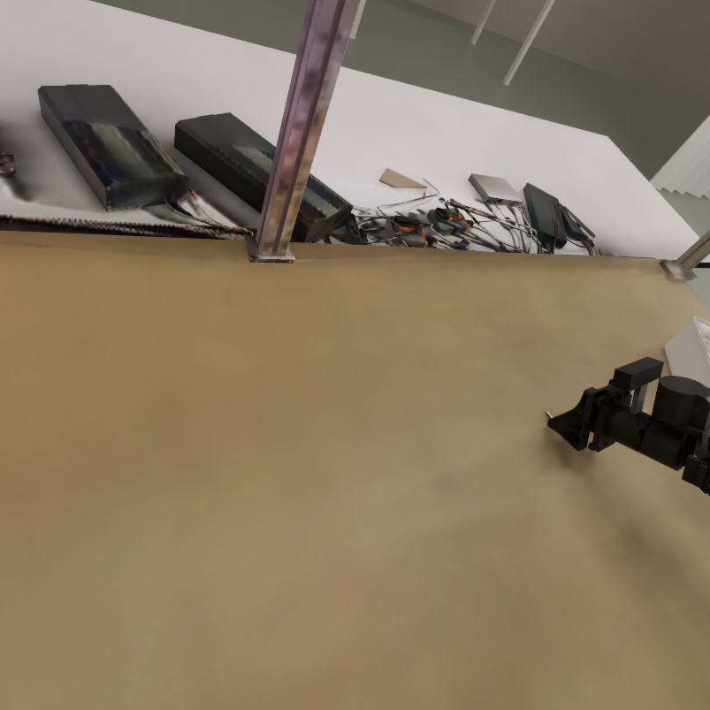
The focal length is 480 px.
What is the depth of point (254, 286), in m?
0.73
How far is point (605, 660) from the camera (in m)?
0.60
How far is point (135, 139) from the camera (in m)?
0.76
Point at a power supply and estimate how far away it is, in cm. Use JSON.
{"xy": [116, 149], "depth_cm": 73.1}
